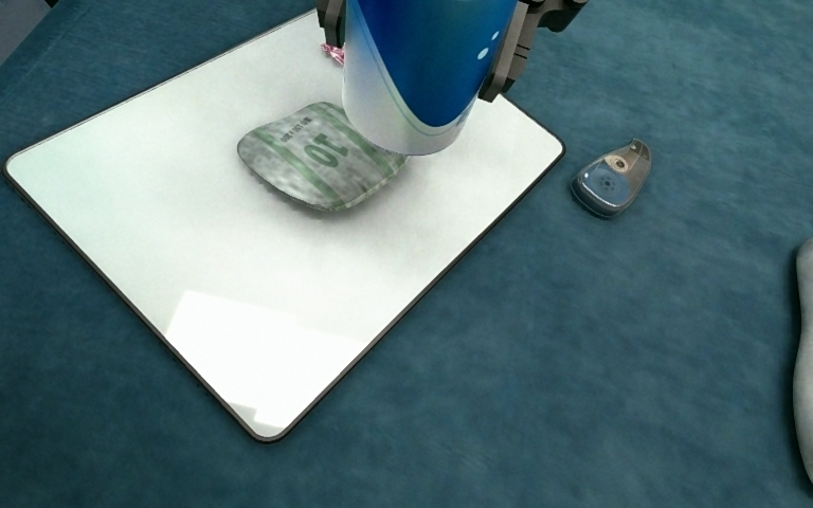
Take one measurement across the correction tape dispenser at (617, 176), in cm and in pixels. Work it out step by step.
Physical size ≈ 3.9 cm
Edges: (598, 157), (636, 195)
Size in pixels = sqrt((636 - 598)^2 + (195 - 157)^2) = 54 px
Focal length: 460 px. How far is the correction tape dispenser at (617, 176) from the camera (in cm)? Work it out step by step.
Distance = focal length * physical size / size in pixels = 460 * 3.9 / 54 = 33.2 cm
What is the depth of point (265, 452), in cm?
23.3
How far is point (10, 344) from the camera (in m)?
0.231
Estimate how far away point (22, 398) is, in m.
0.222
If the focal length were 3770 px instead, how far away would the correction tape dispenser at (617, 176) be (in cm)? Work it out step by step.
Distance = focal length * physical size / size in pixels = 3770 * 3.9 / 54 = 272.3 cm
